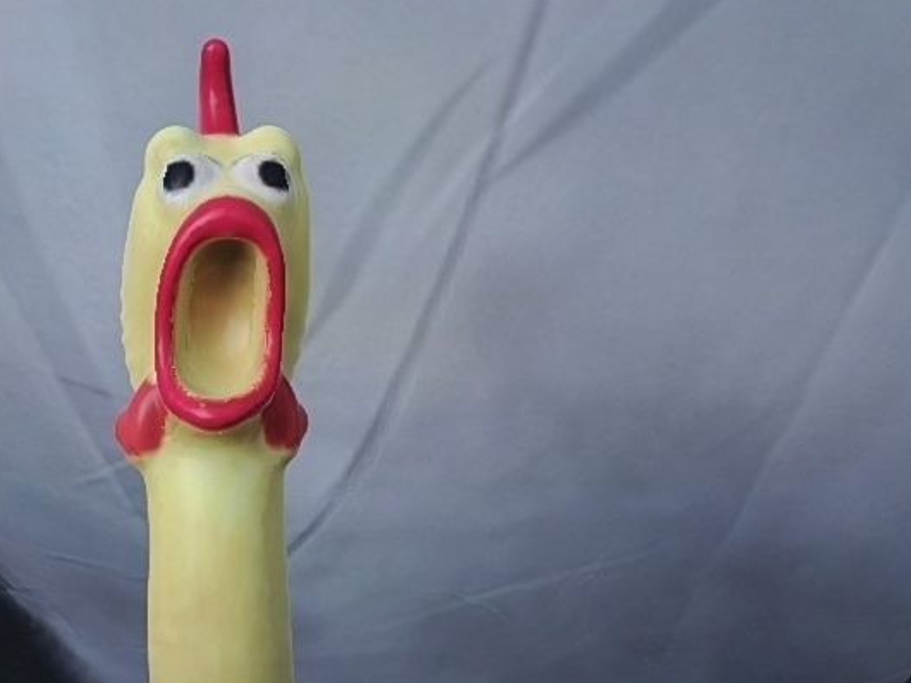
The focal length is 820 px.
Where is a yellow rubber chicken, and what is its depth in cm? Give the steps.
Position in the image: (238, 444)
Edges: (118, 442), (302, 439)
Span in the image = √((302 - 118)² + (442 - 439)²) = 184 px
Physical span ≈ 3.1 cm
Distance = focal length × physical span / span in the image = 820 × 3.1 / 184 = 13.8 cm
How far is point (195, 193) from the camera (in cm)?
12.8
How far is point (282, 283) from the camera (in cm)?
12.8
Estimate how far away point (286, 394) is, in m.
0.139
